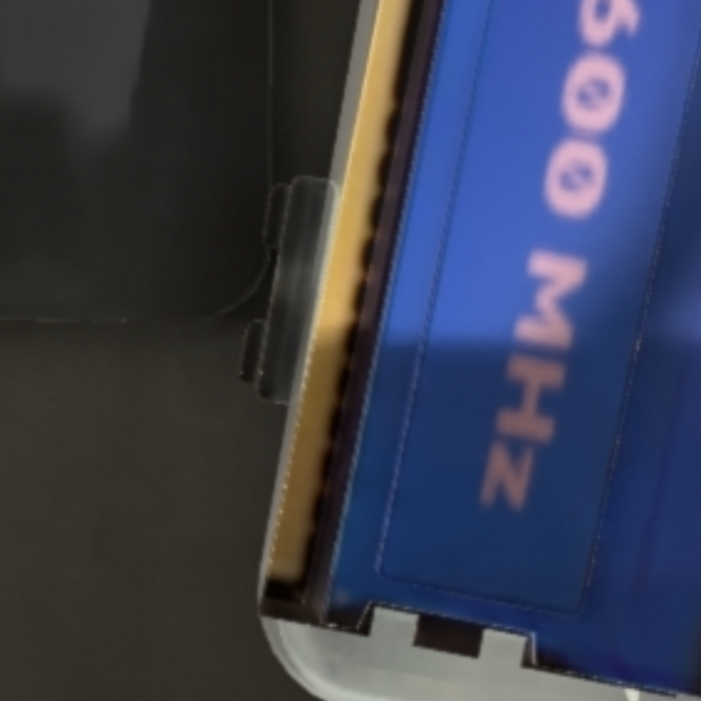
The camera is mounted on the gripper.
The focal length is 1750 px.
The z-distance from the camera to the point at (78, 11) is 0.17 metres.
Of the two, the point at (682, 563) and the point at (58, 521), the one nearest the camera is the point at (682, 563).
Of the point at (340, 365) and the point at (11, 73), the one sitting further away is the point at (11, 73).
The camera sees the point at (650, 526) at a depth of 0.12 metres.
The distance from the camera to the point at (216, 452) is 0.18 metres.
